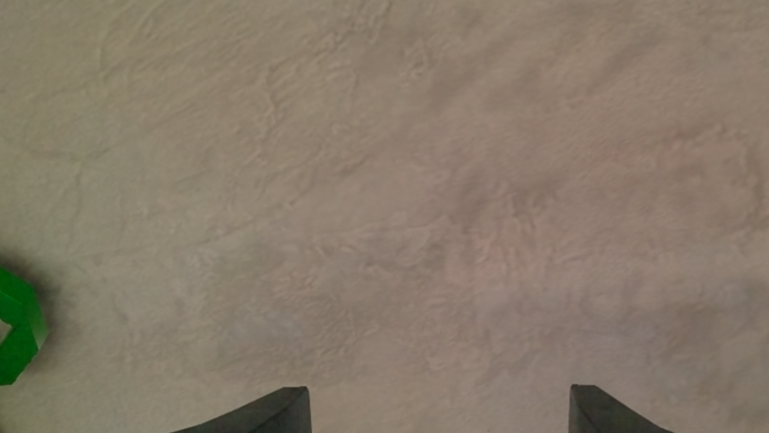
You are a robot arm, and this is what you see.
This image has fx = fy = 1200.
distance, fingertips to the spot at (235, 170): 111 mm
the spot at (411, 113) gripper-relative location: 9 mm left / 23 mm up / 96 mm forward
